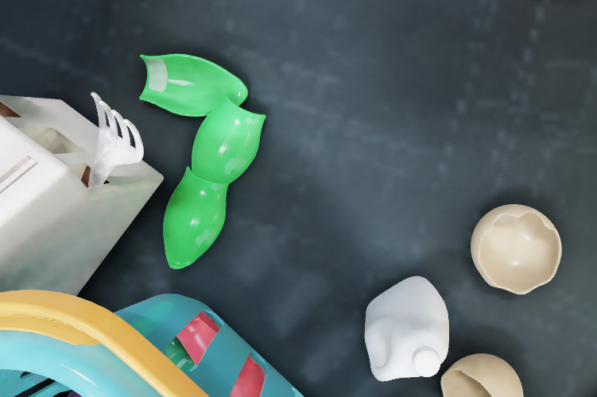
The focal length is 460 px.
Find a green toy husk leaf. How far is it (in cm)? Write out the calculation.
Location: (187, 235)
Endpoints: (165, 211), (219, 232)
Size in pixels = √((219 − 165)² + (232 − 211)²) = 58 px
Actual size ≈ 3.2 cm
Distance = focal length × actual size ÷ size in pixels = 460 × 3.2 ÷ 58 = 25.4 cm
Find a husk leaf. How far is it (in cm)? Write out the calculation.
Location: (188, 85)
Endpoints: (145, 84), (245, 86)
Size in pixels = √((245 − 145)² + (86 − 84)²) = 100 px
Actual size ≈ 5.6 cm
Distance = focal length × actual size ÷ size in pixels = 460 × 5.6 ÷ 100 = 25.8 cm
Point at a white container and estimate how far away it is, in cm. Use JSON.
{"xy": [418, 337], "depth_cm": 20.1}
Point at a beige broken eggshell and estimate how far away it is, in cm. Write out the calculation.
Location: (529, 248)
Endpoints: (472, 234), (559, 262)
Size in pixels = √((559 − 472)² + (262 − 234)²) = 91 px
Actual size ≈ 4.7 cm
Distance = focal length × actual size ÷ size in pixels = 460 × 4.7 ÷ 91 = 23.8 cm
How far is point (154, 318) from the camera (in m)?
0.196
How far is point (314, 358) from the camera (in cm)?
26.5
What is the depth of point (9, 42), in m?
0.257
